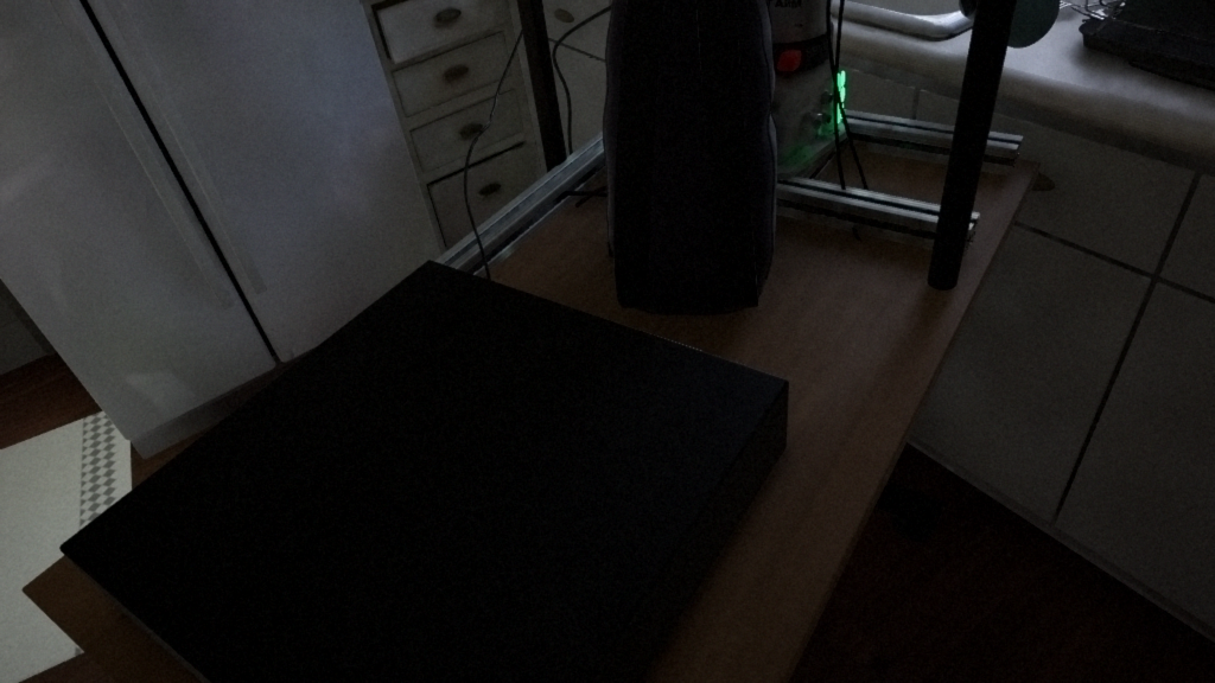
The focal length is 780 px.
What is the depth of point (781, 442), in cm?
70.9
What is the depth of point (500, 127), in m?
2.306
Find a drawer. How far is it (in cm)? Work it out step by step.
Location: (460, 72)
Endpoints: (445, 51), (461, 94)
Apparent size = √((461 − 445)² + (94 − 51)²) = 46 px
Physical size ≈ 12.5 cm
Depth = focal length × physical size ÷ apparent size = 780 × 12.5 ÷ 46 = 212.0 cm
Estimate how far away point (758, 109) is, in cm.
79.6
